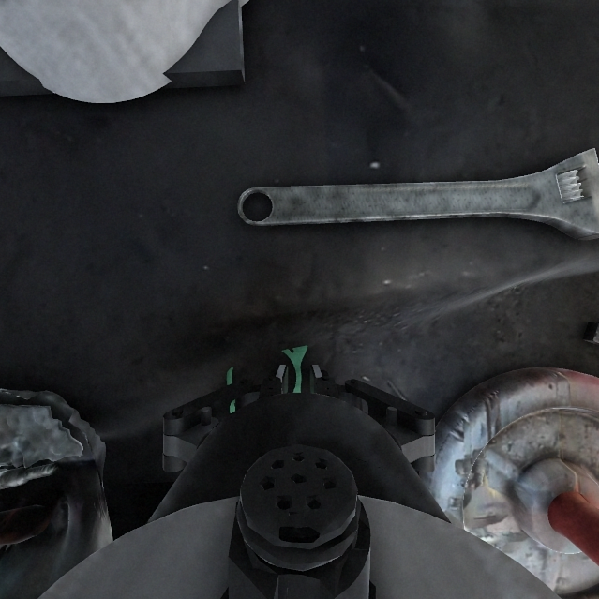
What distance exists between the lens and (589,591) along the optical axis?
0.626ft

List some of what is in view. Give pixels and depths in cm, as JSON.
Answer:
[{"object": "grey adjustable wrench", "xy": [565, 185], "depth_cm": 13.9}, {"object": "green gasket", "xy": [297, 353], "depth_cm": 20.3}]

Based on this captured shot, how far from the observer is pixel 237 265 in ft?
0.49

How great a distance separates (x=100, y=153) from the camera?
0.15m

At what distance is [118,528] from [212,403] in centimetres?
13.6

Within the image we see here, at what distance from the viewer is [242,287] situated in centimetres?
14.9

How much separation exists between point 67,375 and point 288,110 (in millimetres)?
224

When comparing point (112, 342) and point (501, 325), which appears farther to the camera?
point (501, 325)

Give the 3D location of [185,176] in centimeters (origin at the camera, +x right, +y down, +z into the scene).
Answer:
(-7.4, -8.0, 14.9)

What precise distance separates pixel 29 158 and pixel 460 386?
1.204 feet

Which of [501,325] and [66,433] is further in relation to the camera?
[501,325]

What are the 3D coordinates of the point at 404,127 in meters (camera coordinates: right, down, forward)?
(0.069, -0.112, 0.150)

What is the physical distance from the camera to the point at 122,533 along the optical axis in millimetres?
156

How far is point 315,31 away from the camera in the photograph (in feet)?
0.49

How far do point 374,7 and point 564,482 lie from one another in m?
0.37

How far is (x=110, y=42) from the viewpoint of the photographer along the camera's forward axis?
0.391 feet

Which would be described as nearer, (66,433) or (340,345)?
(66,433)

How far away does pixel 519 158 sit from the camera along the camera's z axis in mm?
150
